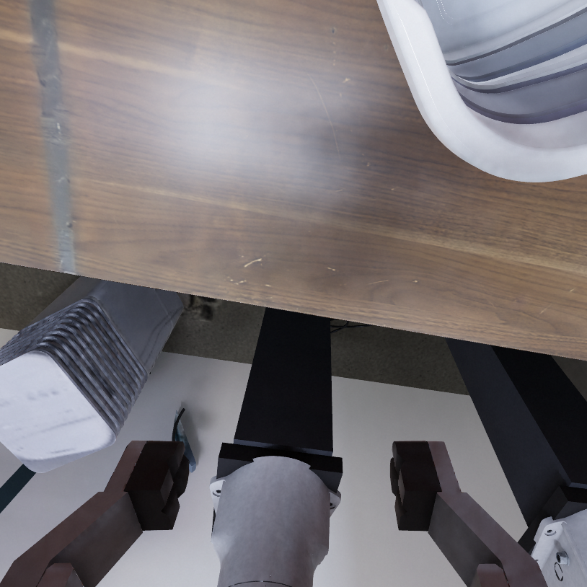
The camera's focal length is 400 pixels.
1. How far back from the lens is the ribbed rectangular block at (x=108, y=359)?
Somewhere near 106.2 centimetres.
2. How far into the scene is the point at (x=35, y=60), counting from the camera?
The point at (x=35, y=60) sits about 33.8 centimetres away.
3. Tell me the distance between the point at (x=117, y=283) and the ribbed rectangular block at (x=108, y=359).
The distance is about 23.0 centimetres.
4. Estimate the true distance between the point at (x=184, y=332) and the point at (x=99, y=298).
Best guess: 50.6 centimetres.
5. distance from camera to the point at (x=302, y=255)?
41.1 centimetres or so.
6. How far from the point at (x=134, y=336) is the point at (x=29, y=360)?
approx 30.4 centimetres
